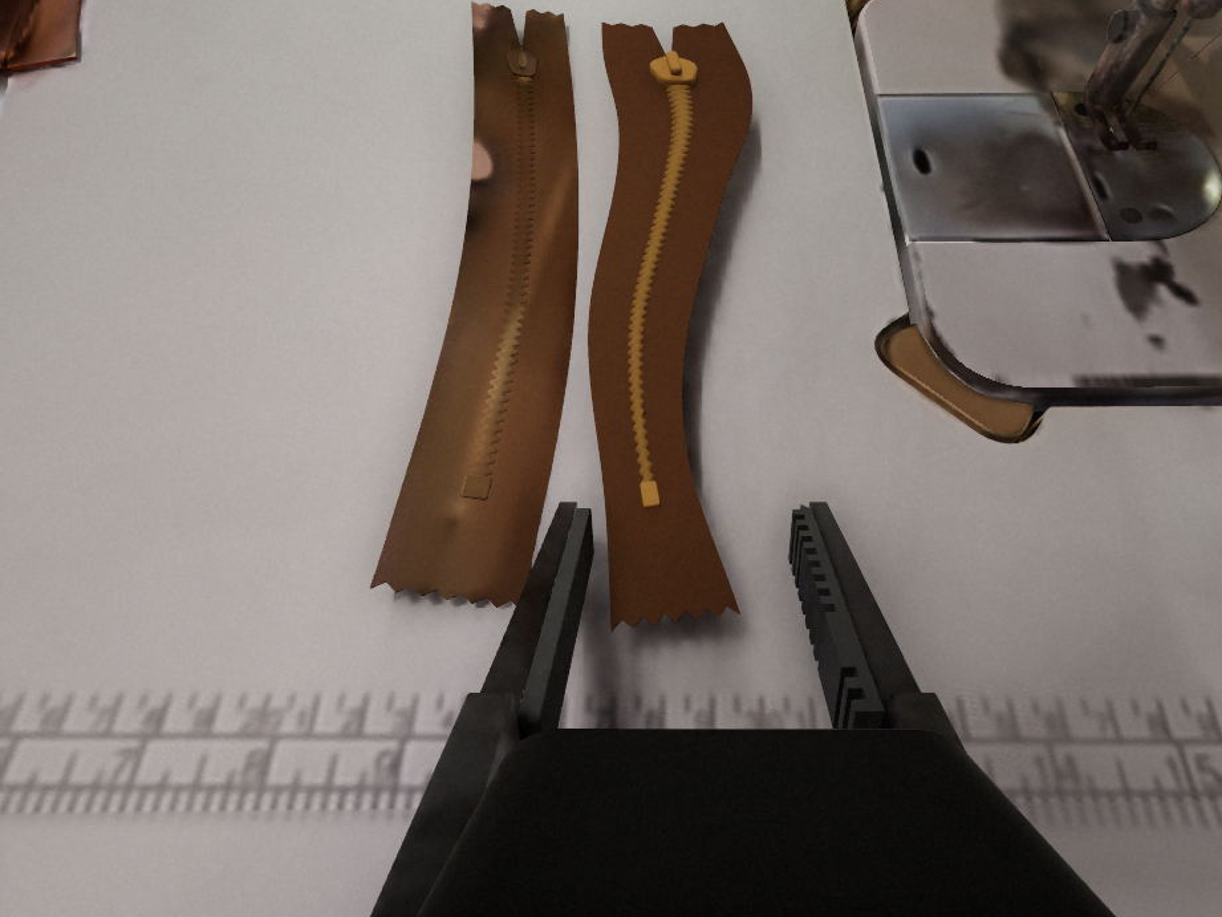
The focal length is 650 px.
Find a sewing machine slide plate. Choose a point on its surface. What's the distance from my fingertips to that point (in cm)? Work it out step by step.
Where the fingertips would meet: pixel (693, 530), depth ~ 13.6 cm
Sewing machine slide plate: pixel (981, 142), depth ~ 20.4 cm
Ahead = object depth - fingertip depth = 20.4 - 13.6 = 6.8 cm
Right of the fingertips ~ 9.2 cm
Down from the fingertips ~ -11.3 cm
Straight-line distance = sqrt(ahead**2 + right**2 + down**2) = sqrt(6.8**2 + 9.2**2 + (-11.3)**2) = 16.1 cm
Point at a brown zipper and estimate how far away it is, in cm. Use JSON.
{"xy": [699, 85], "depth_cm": 19.9}
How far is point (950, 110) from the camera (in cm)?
21.1
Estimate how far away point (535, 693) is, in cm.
8.8
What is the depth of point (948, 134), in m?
0.206
